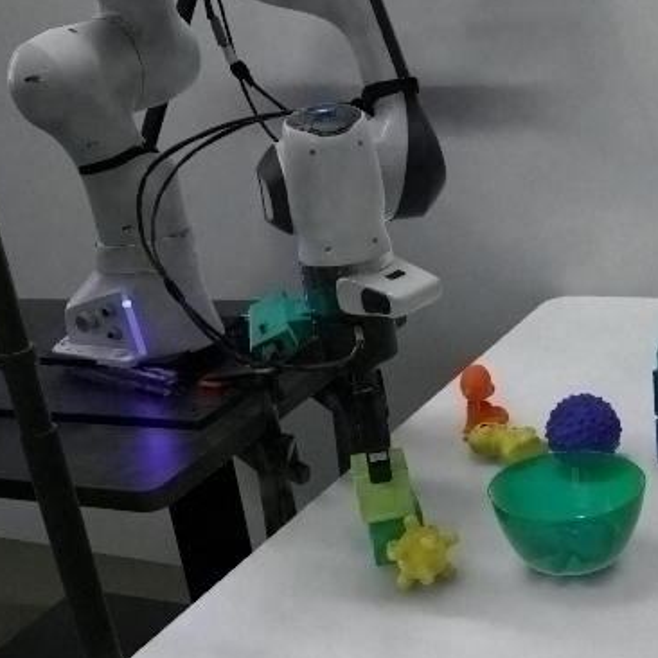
- How wide is the green bowl @ (577,524)?
- About 135 mm.
- Work out how far the yellow toy @ (423,545) is from the camera's viewpoint.
- It's about 1222 mm away.
